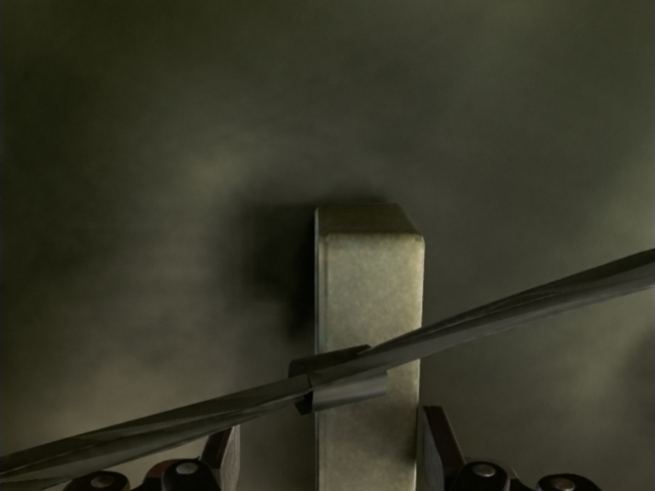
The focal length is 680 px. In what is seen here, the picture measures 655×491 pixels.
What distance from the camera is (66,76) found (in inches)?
9.32

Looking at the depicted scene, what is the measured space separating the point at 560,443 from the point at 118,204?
0.622 ft

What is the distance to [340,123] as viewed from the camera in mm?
239

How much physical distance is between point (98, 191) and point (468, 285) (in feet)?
0.455

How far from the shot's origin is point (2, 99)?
23.9 cm

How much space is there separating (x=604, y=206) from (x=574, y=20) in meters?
0.066

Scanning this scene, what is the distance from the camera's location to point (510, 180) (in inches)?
9.51

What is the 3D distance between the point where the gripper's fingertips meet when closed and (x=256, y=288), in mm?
63

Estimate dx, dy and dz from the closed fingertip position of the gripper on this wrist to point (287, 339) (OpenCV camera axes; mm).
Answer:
(-16, -22, 43)

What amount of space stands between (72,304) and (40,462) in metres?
0.157

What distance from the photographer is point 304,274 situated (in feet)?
0.818

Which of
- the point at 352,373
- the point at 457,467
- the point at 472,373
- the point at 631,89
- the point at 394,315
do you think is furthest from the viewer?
the point at 472,373

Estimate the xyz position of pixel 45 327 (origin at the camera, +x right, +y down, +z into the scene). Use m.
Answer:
(-0.106, 0.031, 0.255)

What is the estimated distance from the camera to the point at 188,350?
0.839ft

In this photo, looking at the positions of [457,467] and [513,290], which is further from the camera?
[513,290]

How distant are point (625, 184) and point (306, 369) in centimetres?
16.4

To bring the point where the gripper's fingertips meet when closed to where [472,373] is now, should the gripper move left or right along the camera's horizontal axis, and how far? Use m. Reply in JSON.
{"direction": "right", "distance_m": 0.054}

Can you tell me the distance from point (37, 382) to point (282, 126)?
0.135 metres

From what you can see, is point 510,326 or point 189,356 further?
point 189,356

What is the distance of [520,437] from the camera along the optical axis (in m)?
0.261

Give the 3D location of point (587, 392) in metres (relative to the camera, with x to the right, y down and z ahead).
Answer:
(0.098, 0.056, 0.257)

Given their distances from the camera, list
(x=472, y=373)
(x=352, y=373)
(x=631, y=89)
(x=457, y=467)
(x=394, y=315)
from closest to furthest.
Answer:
(x=352, y=373) < (x=457, y=467) < (x=394, y=315) < (x=631, y=89) < (x=472, y=373)

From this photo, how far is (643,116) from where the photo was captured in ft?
0.777

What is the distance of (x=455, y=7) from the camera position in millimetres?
230

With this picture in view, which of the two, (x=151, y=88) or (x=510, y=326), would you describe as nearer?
(x=510, y=326)

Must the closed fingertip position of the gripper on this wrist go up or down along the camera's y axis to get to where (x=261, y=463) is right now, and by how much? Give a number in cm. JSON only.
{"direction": "down", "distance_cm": 2.8}

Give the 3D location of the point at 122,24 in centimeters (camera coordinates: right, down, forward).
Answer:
(-7.0, -7.6, 23.3)
